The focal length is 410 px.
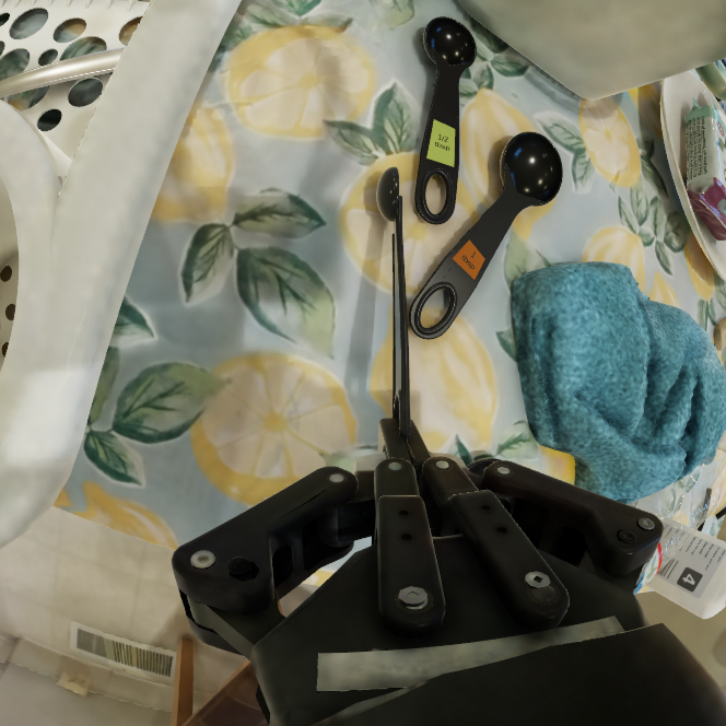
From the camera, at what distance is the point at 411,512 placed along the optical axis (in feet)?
0.307

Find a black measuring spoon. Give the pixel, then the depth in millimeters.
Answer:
(393, 211), 175 millimeters

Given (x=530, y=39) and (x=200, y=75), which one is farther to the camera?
(x=530, y=39)

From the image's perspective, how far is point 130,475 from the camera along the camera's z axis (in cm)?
16.9

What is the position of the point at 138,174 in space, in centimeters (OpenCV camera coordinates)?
(-4.5, -3.8, 6.9)

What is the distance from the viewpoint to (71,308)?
0.066 meters

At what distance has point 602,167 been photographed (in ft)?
0.792

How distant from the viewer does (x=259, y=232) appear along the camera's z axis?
0.178 m

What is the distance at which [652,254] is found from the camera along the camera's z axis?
26.2cm

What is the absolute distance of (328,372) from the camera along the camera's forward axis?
19.3 cm

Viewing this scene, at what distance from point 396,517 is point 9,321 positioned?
18.4 cm

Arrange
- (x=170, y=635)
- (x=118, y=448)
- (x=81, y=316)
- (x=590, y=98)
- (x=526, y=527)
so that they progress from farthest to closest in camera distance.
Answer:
(x=170, y=635), (x=590, y=98), (x=118, y=448), (x=526, y=527), (x=81, y=316)

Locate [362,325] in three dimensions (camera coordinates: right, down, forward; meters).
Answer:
(0.000, -0.018, 0.197)

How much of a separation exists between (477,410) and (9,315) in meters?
0.245

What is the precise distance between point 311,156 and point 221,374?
11.2 centimetres

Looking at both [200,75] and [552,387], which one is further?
[552,387]

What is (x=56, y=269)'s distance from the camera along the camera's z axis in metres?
0.064

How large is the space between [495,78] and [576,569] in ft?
0.863

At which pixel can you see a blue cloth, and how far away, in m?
[613, 344], 0.192 m
